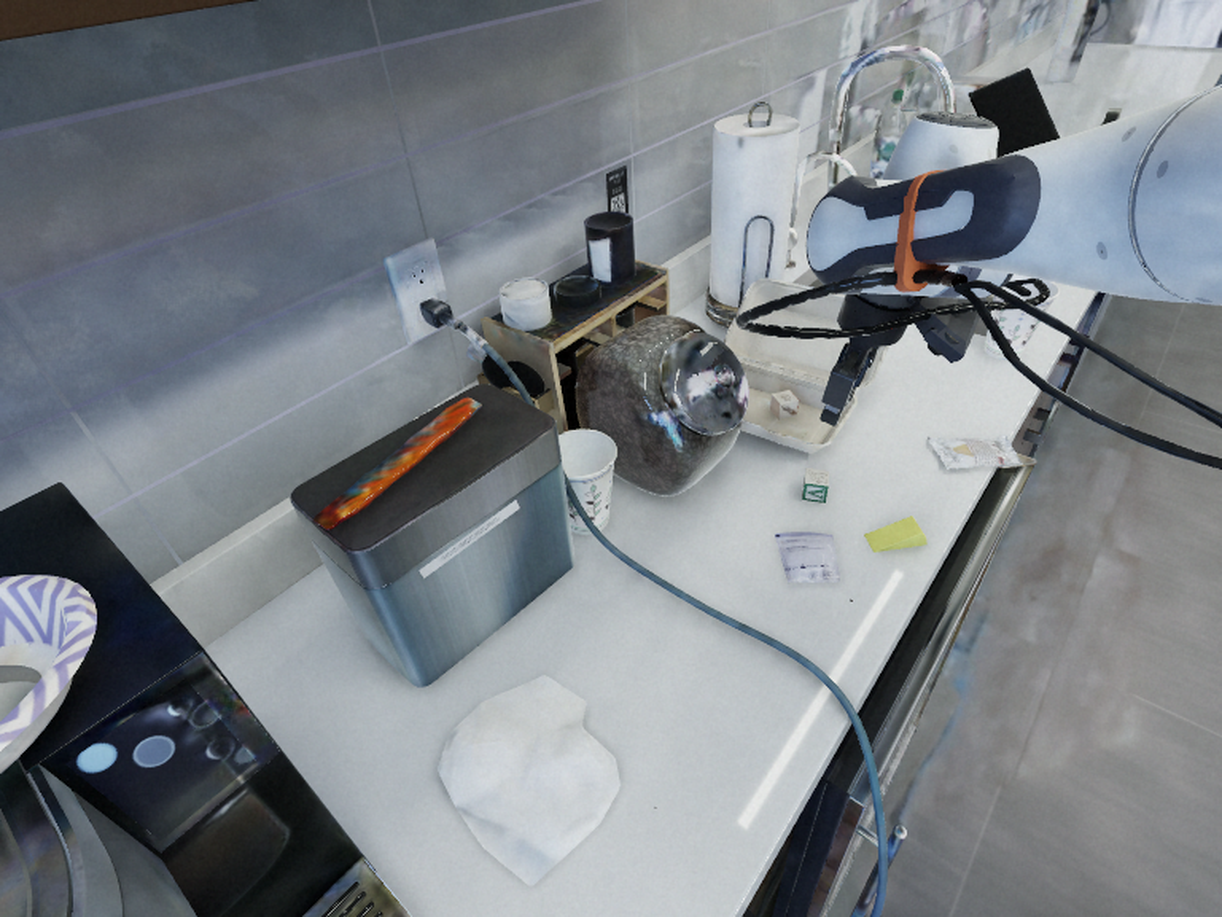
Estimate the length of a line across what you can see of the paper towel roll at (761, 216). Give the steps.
True size: about 13.3 cm
Opposite edges: (711, 211), (790, 219)
Apparent size = sqrt((790 - 711)^2 + (219 - 211)^2) = 79 px
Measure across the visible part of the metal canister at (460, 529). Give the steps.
True size: about 25.0 cm
Opposite edges: (343, 596), (563, 471)
Apparent size = sqrt((563 - 343)^2 + (596 - 471)^2) = 253 px
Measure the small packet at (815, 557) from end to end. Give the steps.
True size: about 6.4 cm
Opposite edges: (781, 557), (836, 557)
Apparent size = 836 - 781 = 55 px
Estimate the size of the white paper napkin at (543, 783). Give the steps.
True size: about 16.2 cm
Opposite edges: (474, 710), (590, 833)
Apparent size = sqrt((590 - 474)^2 + (833 - 710)^2) = 169 px
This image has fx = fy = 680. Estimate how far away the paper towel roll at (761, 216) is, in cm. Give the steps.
Depth = focal length * true size / apparent size = 680 * 13.3 / 79 = 114.5 cm
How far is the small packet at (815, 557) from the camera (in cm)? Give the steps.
Depth = focal length * true size / apparent size = 680 * 6.4 / 55 = 79.1 cm
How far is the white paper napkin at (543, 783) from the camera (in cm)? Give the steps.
Depth = focal length * true size / apparent size = 680 * 16.2 / 169 = 65.2 cm
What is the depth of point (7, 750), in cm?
30.2
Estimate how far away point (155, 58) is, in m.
0.552
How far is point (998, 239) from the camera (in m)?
0.414
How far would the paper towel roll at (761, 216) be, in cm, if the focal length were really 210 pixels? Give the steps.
Depth = focal length * true size / apparent size = 210 * 13.3 / 79 = 35.4 cm
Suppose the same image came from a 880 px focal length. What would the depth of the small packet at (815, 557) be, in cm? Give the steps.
Depth = focal length * true size / apparent size = 880 * 6.4 / 55 = 102.4 cm
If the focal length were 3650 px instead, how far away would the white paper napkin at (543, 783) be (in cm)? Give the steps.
Depth = focal length * true size / apparent size = 3650 * 16.2 / 169 = 349.9 cm
